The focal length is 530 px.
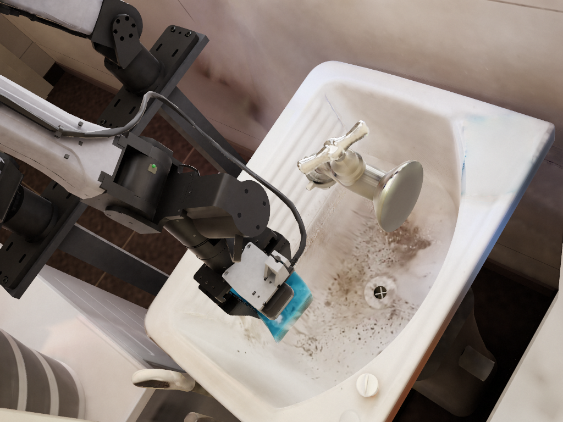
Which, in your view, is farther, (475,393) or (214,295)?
(475,393)

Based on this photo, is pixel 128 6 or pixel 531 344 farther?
pixel 531 344

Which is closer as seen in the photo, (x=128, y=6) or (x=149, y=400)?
(x=128, y=6)

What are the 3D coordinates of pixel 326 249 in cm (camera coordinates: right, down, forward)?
(7.8, 6.6, 91.1)

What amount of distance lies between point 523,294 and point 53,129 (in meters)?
1.34

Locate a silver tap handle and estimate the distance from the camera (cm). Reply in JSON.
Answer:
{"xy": [329, 149], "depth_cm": 36.8}

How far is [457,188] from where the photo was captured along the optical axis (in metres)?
0.84

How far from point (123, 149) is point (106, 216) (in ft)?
5.99

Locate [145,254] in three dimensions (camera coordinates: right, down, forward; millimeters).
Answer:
(-524, 167, 2053)

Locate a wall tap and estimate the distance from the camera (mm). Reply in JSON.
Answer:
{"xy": [390, 193], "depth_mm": 371}

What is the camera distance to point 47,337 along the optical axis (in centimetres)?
92.4

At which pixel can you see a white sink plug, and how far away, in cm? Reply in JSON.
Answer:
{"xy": [368, 388], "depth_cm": 61.3}

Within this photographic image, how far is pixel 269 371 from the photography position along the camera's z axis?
80.6 centimetres

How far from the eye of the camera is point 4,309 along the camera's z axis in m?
1.00

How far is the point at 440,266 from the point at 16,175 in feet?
2.17

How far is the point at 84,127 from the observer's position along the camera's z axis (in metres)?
0.48

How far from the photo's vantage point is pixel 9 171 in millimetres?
659

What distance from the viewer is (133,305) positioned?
144.1 centimetres

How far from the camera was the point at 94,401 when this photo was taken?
828 mm

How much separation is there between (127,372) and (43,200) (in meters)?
0.29
